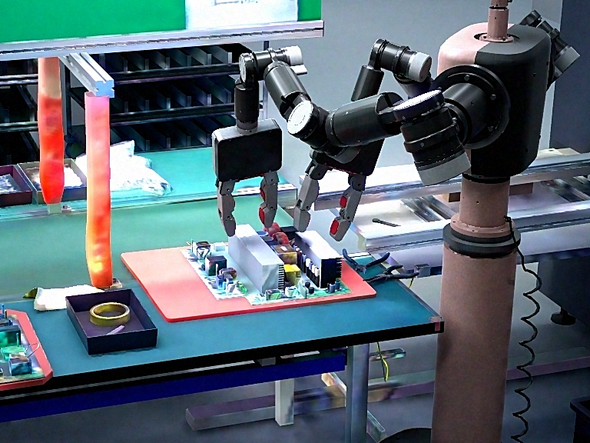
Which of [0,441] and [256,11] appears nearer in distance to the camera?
[256,11]

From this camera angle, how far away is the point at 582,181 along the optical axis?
4005mm

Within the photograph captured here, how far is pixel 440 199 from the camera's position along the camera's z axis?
391.9 cm

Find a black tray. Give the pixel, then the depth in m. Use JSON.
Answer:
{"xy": [134, 329], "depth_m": 2.889}

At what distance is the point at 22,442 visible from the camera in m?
3.848

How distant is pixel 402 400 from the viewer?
162.83 inches

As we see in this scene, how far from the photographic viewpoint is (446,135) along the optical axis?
250.8 cm

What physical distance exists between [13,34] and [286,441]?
142.1 cm

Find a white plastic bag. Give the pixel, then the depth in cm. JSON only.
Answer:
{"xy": [130, 181], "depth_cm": 368.1}

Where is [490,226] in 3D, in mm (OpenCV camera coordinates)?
(407, 10, 2948)

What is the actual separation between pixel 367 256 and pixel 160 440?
0.941 m

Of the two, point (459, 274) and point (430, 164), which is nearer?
point (430, 164)

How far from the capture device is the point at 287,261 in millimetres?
3123

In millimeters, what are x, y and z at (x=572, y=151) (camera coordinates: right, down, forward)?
(855, -214, 4362)

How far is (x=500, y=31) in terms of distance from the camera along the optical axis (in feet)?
9.297

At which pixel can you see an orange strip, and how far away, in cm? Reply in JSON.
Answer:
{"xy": [99, 256], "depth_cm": 303.5}

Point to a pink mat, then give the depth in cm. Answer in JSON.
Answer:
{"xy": [156, 270], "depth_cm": 316.6}

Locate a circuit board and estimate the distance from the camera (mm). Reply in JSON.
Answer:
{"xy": [266, 271], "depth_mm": 3032}

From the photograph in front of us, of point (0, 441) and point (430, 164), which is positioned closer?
point (430, 164)

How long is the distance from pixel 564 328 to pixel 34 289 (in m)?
2.179

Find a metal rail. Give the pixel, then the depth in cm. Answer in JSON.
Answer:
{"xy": [409, 240], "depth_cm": 340.6}

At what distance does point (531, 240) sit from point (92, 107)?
1284 mm

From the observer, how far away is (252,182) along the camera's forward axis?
3.775 meters
